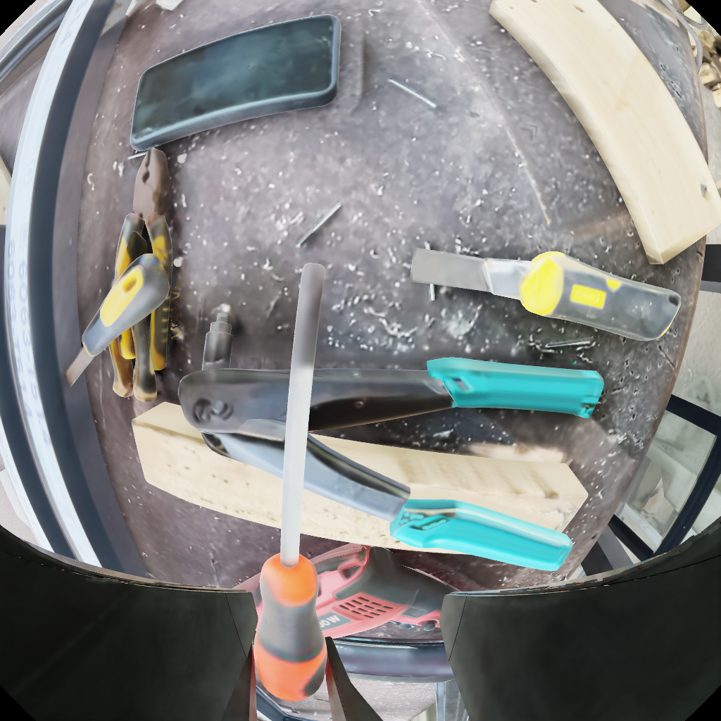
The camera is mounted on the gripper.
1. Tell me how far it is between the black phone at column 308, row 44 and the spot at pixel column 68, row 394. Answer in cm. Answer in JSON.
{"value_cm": 35.1}
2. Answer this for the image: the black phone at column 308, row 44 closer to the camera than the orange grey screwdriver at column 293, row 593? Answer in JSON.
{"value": false}
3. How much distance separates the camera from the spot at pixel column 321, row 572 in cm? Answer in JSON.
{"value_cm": 21.3}
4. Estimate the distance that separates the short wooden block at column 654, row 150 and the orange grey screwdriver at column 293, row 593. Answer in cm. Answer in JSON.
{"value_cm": 31.3}
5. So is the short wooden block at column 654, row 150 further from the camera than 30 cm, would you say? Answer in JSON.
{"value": false}
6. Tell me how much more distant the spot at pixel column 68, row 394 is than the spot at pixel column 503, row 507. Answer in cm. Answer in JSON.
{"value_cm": 5.1}
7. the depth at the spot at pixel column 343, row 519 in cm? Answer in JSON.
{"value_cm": 19.5}
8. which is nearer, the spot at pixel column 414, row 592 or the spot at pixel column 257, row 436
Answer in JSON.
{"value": "spot at pixel column 257, row 436"}
